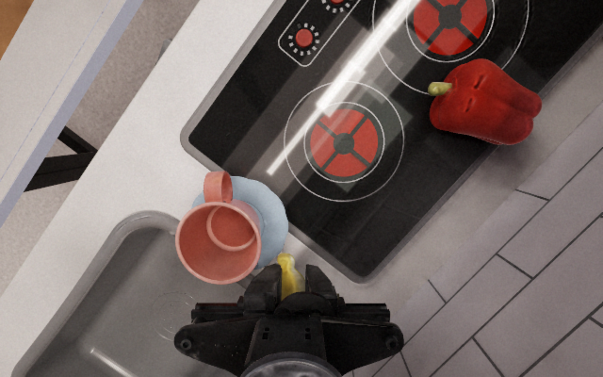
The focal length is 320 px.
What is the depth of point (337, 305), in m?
0.156
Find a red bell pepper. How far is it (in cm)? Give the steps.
Position in the image: (467, 107)
Opposite edges: (429, 85), (537, 114)
Span in the image = sqrt((537 - 429)**2 + (114 - 85)**2) = 112 px
Real span ~ 7.0 cm
Distance = focal length * real span / span in the image = 320 * 7.0 / 112 = 20.0 cm
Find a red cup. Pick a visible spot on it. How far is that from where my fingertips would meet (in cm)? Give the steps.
Where the fingertips would meet: at (293, 282), depth ~ 20.5 cm
Red cup: at (212, 255), depth ~ 24.1 cm
Forward = object depth - fingertip depth = 24.1 - 20.5 = 3.6 cm
Right of the fingertips ~ -6.2 cm
Down from the fingertips ~ -0.9 cm
Distance = sqrt(forward**2 + right**2 + down**2) = sqrt(3.6**2 + (-6.2)**2 + (-0.9)**2) = 7.2 cm
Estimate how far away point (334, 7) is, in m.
0.224
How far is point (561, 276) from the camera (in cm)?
17.2
